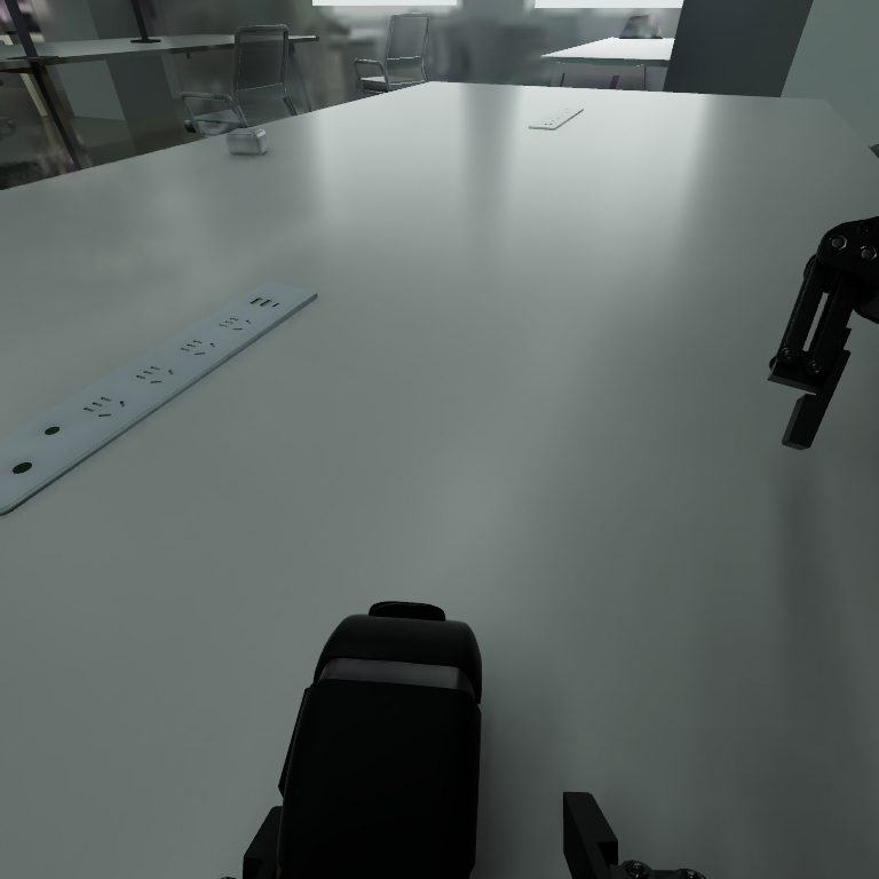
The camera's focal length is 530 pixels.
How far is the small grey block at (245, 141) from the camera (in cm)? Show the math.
Physical size ~ 7.1 cm
Opposite edges: (226, 141), (267, 141)
Size in pixels = 267 - 226 = 41 px
Depth = focal length * physical size / size in pixels = 530 * 7.1 / 41 = 91.8 cm
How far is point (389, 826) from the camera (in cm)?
10.5
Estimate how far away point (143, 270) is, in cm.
53.5
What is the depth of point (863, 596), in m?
0.239
